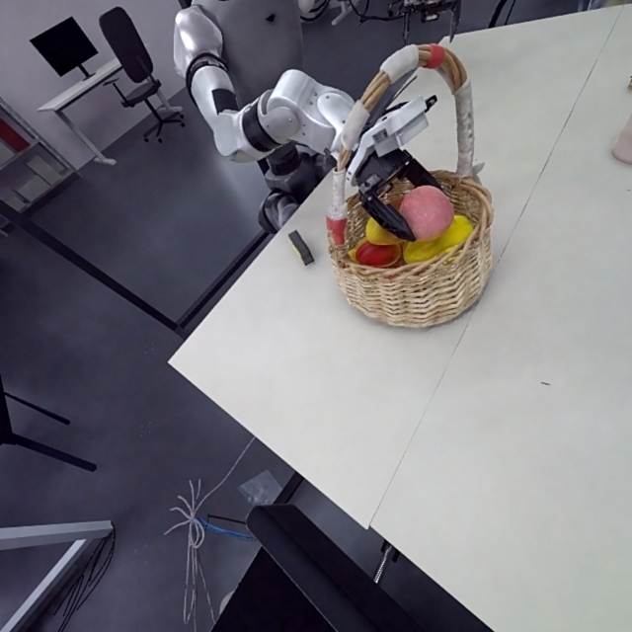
### Find which of the spot at pixel column 223, row 520 and the wicker basket at column 459, row 291 lies farther from the camera.
The spot at pixel column 223, row 520.

### What's the range from the camera to the pink peach at column 436, row 214? [m]
The pink peach at column 436, row 214 sits about 0.310 m away.

### Need depth of the spot at pixel column 445, row 202 from the camera. [m]
0.317 m from the camera.

### Distance from camera to the spot at pixel column 14, row 529: does it exceed 2 m? Write 1 for yes and 0 for no.
0

### What's the range from the camera to the spot at pixel column 242, row 371? [m]
About 0.433 m from the camera.

### Compute the norm of the vector from the spot at pixel column 370, row 140 to the pink peach at column 436, row 214. [m]
Just about 0.106 m.

